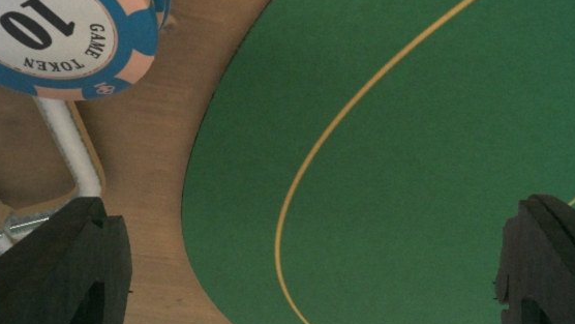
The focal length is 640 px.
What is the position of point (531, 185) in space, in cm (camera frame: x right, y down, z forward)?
(8.2, 0.8, 21.4)

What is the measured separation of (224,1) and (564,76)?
9.1 cm

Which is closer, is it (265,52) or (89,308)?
(89,308)

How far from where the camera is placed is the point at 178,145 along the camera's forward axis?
20.3 centimetres

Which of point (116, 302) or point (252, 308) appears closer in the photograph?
point (116, 302)

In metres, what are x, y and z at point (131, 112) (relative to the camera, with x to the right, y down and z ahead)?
(-0.046, -0.015, 0.190)

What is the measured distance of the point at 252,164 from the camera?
20.6 cm

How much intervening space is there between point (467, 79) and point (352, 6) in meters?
0.041

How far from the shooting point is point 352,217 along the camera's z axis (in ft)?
0.763

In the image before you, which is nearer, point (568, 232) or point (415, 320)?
point (568, 232)

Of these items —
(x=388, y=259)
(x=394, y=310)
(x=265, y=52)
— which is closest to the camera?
(x=265, y=52)

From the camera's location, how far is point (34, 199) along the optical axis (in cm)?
23.1

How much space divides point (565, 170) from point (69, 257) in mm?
176

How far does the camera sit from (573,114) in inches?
7.21

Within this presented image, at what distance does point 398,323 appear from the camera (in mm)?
316

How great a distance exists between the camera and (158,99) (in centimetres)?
18.5

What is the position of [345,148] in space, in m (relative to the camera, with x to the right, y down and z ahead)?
(0.018, -0.004, 0.198)

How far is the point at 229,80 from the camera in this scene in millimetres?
174

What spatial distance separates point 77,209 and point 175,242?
0.173 metres

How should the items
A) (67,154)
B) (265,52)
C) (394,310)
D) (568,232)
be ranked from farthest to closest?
(394,310) → (67,154) → (265,52) → (568,232)

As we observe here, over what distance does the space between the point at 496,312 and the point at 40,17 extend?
10.18 inches

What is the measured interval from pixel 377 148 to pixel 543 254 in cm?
12.3

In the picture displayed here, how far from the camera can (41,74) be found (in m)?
0.120
